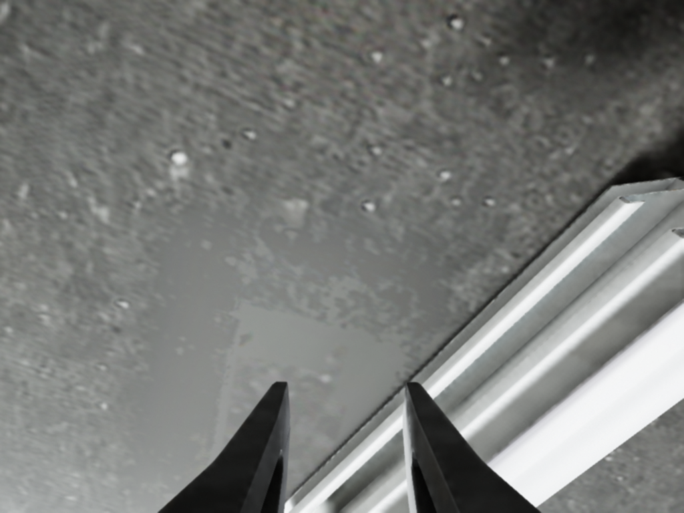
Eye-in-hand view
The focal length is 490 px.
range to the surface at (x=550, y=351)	16.7 centimetres
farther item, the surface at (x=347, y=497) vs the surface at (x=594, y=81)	The surface at (x=347, y=497)
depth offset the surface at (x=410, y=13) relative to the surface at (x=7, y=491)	-10.2 centimetres
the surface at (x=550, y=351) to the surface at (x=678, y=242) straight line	5.1 centimetres
